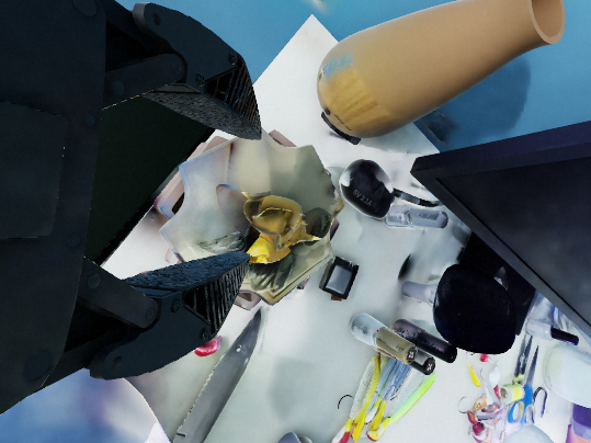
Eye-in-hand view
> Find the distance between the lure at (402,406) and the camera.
about 434 mm
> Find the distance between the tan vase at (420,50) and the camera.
about 227 mm
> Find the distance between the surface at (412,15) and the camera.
about 240 mm
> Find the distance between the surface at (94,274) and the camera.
about 103 mm
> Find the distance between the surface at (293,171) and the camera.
about 282 mm
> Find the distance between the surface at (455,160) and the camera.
about 263 mm
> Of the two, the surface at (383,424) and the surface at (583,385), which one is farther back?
the surface at (583,385)
